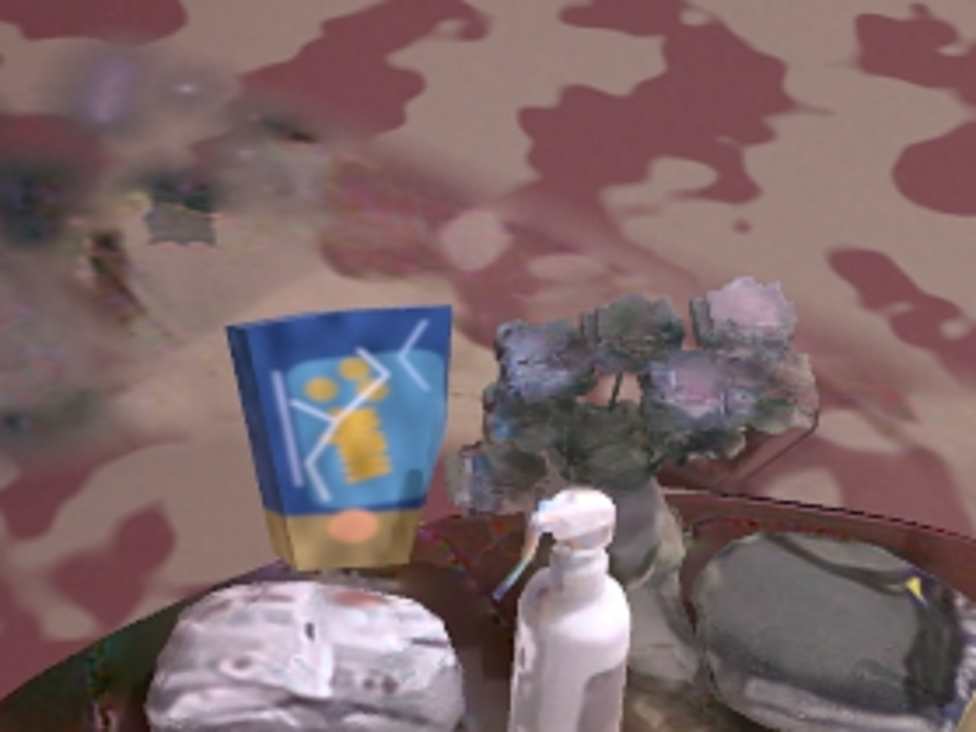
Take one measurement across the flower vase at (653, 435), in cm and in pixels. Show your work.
Actual span ≈ 17.8 cm
Edge pixels: (447, 484), (818, 397)
Span in pixels = √((818 - 447)² + (484 - 397)²) = 381 px
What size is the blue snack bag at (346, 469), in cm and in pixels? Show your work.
Actual span ≈ 11.8 cm
Edge pixels: (337, 312), (353, 566)
Span in pixels = √((353 - 337)² + (566 - 312)²) = 255 px
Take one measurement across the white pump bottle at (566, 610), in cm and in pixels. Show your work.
Actual span ≈ 4.7 cm
Edge pixels: (518, 607), (628, 615)
Span in pixels = √((628 - 518)² + (615 - 607)²) = 110 px
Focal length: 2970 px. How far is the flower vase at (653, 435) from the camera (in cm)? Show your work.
Distance from the camera = focal length · actual span / span in pixels = 2970 · 17.8 / 381 = 138.8 cm
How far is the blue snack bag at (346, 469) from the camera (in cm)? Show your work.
Distance from the camera = focal length · actual span / span in pixels = 2970 · 11.8 / 255 = 137.4 cm
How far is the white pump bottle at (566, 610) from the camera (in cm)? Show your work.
Distance from the camera = focal length · actual span / span in pixels = 2970 · 4.7 / 110 = 126.9 cm
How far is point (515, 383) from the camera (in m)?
1.341
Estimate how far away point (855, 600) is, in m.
1.391
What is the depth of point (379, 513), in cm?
139.0
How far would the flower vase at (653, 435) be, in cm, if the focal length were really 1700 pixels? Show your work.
Distance from the camera = focal length · actual span / span in pixels = 1700 · 17.8 / 381 = 79.4 cm
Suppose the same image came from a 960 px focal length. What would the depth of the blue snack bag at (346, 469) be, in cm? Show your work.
Distance from the camera = focal length · actual span / span in pixels = 960 · 11.8 / 255 = 44.4 cm
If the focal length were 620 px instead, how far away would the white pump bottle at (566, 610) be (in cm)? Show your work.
Distance from the camera = focal length · actual span / span in pixels = 620 · 4.7 / 110 = 26.5 cm
